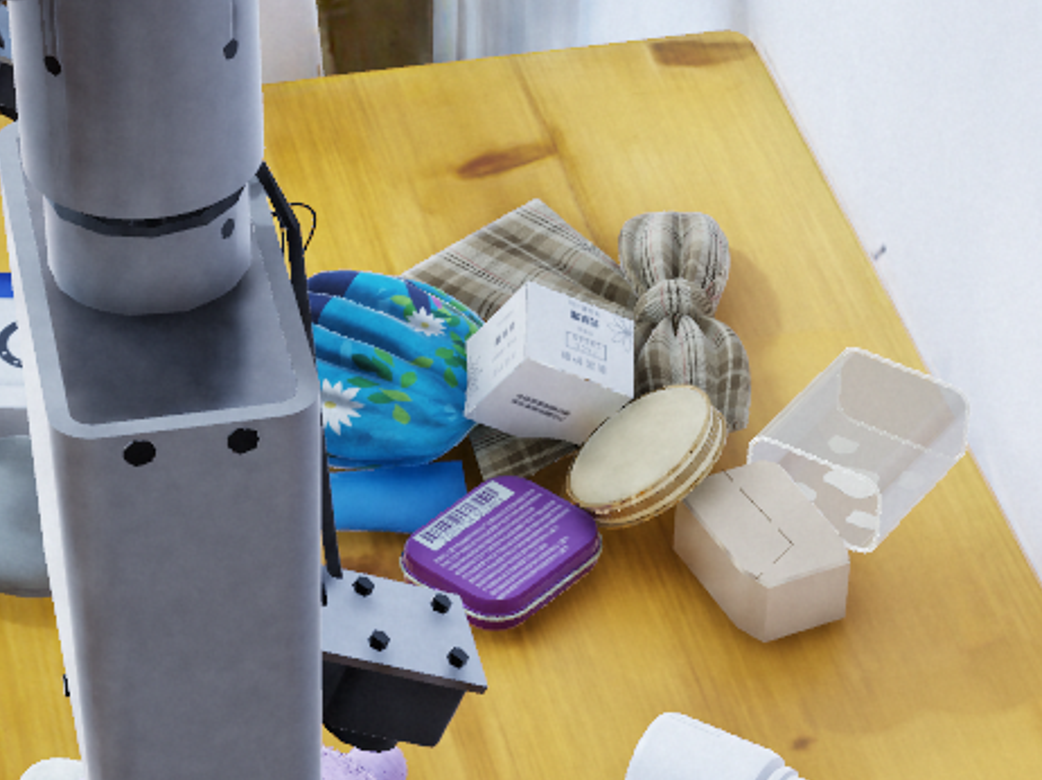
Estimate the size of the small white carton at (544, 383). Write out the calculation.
Physical size ≈ 4.7 cm
Edges: (525, 437), (575, 299)
Size in pixels = √((575 - 525)² + (437 - 299)²) = 147 px
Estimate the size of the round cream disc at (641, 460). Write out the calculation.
Physical size ≈ 5.2 cm
Edges: (589, 513), (707, 395)
Size in pixels = √((707 - 589)² + (513 - 395)²) = 167 px
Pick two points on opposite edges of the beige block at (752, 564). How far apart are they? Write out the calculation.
Physical size ≈ 4.2 cm
Edges: (713, 598), (818, 511)
Size in pixels = √((818 - 713)² + (598 - 511)²) = 136 px
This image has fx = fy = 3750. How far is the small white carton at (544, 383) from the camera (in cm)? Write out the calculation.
Distance = focal length · physical size / size in pixels = 3750 · 4.7 / 147 = 119.9 cm
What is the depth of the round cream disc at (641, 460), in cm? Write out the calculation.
Distance = focal length · physical size / size in pixels = 3750 · 5.2 / 167 = 116.8 cm
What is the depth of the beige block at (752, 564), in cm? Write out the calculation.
Distance = focal length · physical size / size in pixels = 3750 · 4.2 / 136 = 115.8 cm
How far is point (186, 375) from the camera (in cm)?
60.5
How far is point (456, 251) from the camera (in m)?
1.293
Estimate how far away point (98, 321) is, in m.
0.617
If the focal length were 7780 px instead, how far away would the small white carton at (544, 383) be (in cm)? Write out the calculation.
Distance = focal length · physical size / size in pixels = 7780 · 4.7 / 147 = 248.7 cm
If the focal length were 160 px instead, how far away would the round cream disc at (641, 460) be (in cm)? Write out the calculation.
Distance = focal length · physical size / size in pixels = 160 · 5.2 / 167 = 5.0 cm
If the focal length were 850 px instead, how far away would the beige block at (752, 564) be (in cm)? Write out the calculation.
Distance = focal length · physical size / size in pixels = 850 · 4.2 / 136 = 26.2 cm
